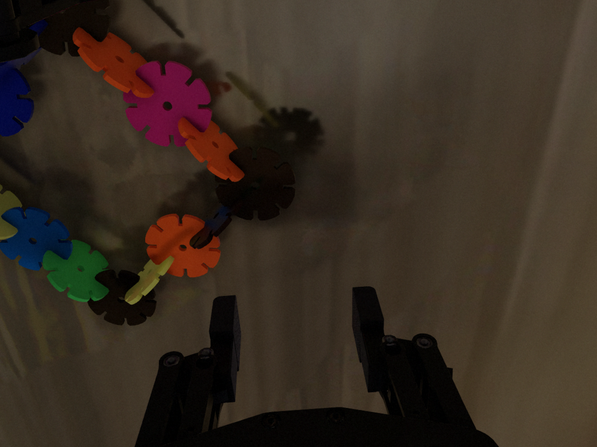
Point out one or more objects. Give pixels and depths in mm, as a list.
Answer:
- pink snowflake block (198, 91): 181 mm
- dark slotted snowflake disc (215, 217): 211 mm
- green connector (65, 268): 220 mm
- brown snowflake block (270, 192): 202 mm
- orange snowflake block (114, 66): 171 mm

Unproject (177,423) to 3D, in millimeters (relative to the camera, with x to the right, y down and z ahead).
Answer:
(-36, 59, 150)

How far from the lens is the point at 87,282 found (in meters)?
0.225

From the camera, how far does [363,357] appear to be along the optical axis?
16.2 centimetres

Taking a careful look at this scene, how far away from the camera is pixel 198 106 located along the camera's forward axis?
185mm

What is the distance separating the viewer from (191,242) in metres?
0.210

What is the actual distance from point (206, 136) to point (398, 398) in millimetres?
115

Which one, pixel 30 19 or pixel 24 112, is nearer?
pixel 30 19

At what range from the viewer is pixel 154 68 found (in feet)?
0.583

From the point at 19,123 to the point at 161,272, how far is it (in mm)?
79

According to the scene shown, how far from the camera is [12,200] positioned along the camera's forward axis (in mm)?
222

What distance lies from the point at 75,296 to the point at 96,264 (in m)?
0.023

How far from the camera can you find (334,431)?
12.4cm

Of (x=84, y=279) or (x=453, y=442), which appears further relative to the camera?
(x=84, y=279)

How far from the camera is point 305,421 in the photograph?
0.415 ft

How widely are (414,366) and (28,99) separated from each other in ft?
0.542

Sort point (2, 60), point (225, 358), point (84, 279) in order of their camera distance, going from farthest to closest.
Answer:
point (84, 279)
point (225, 358)
point (2, 60)

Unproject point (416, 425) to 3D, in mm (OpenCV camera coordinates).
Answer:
(29, 49, 124)
